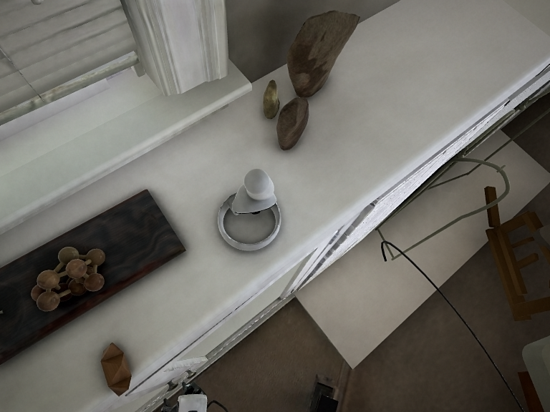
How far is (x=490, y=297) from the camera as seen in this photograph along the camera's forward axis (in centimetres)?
176.4

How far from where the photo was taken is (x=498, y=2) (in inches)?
30.45

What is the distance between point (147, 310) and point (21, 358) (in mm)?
161

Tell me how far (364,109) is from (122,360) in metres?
0.55

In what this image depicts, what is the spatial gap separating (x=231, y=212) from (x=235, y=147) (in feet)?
0.38

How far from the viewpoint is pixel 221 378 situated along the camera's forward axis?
1.53m

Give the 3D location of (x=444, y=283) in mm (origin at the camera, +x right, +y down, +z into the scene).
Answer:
(859, 394, 1772)

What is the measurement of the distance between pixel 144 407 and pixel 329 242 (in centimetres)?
103.8

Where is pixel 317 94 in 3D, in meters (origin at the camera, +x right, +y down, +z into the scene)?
(0.078, -0.205, 0.638)

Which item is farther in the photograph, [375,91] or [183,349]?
[375,91]

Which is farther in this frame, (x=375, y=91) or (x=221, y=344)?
(x=221, y=344)

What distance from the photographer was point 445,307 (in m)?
1.73

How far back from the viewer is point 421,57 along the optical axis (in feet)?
2.27

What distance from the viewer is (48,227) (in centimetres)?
50.8

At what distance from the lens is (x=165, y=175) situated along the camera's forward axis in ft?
1.82

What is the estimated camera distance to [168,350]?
467 millimetres

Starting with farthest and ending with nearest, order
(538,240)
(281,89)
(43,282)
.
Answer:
(538,240) → (281,89) → (43,282)

